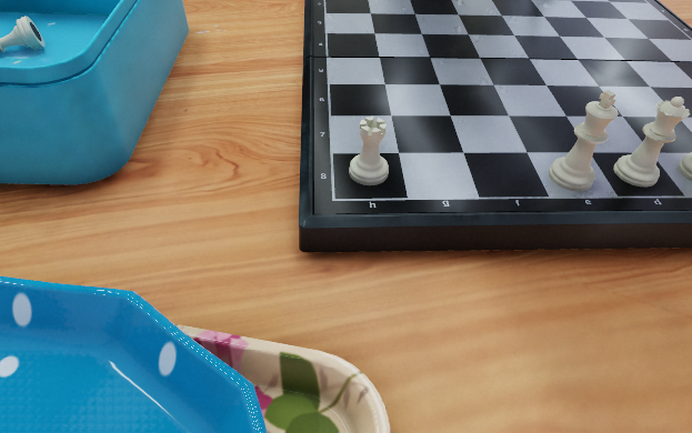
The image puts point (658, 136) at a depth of 212 millimeters.
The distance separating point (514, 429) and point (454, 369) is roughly 27 millimeters.
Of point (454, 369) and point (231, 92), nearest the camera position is point (454, 369).
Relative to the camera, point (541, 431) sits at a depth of 164 millimeters.
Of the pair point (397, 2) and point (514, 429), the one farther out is point (397, 2).
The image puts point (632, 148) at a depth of 246 millimeters.
